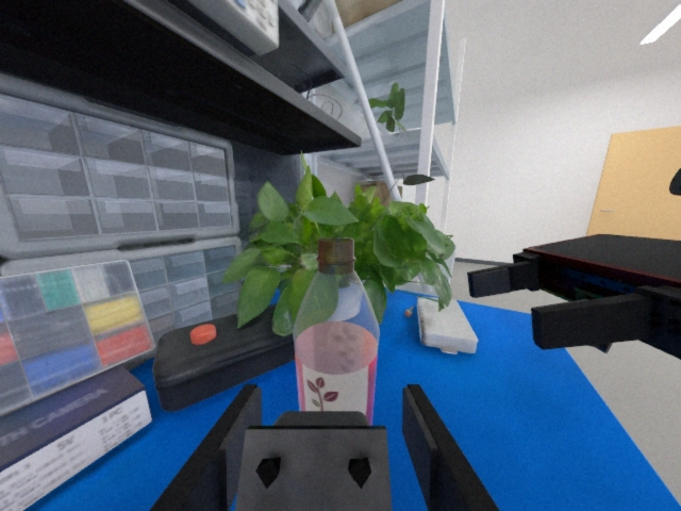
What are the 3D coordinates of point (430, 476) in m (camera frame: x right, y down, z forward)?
(0.035, 0.085, 0.081)

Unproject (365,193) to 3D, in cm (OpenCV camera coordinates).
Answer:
(5.4, -13.5, 45.5)

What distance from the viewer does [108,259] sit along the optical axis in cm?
29.3

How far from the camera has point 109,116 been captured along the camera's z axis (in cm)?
27.9

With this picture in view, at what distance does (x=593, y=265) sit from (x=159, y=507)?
294 mm

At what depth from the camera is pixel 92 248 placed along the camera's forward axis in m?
0.28

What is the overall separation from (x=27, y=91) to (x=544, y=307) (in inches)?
20.91

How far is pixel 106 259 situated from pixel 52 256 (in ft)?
0.15

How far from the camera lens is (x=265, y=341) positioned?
1.008ft

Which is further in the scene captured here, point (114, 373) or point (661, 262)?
point (114, 373)

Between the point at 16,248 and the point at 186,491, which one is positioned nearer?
the point at 186,491

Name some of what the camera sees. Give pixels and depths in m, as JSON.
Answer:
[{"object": "clear bottle", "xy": [327, 331], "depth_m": 0.133}, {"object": "grey parts drawer cabinet", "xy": [99, 167], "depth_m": 0.272}, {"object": "small plant", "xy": [399, 106], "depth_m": 0.812}, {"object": "green potted plant", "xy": [382, 248], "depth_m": 0.301}]

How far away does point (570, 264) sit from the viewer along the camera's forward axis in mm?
194

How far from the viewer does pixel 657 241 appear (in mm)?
189

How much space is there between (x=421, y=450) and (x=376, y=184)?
1216 mm

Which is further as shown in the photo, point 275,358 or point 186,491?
point 275,358

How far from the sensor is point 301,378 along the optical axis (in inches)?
5.89

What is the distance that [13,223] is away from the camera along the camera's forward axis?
22.8 centimetres
